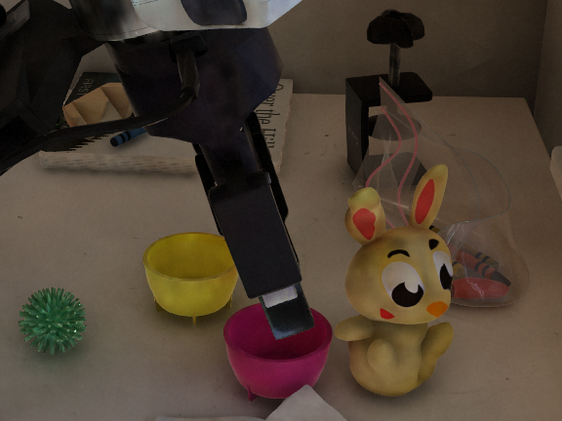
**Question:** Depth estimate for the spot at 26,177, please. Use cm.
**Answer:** 87.3 cm

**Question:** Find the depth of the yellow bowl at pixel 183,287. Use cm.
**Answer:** 68.4 cm

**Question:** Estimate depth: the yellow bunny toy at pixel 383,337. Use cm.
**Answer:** 61.8 cm

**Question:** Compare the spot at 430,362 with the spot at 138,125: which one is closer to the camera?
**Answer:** the spot at 138,125

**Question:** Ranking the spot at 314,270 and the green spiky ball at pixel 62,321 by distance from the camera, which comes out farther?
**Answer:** the spot at 314,270

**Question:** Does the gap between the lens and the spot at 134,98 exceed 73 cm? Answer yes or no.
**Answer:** no

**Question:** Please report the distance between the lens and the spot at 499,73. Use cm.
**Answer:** 101.0 cm

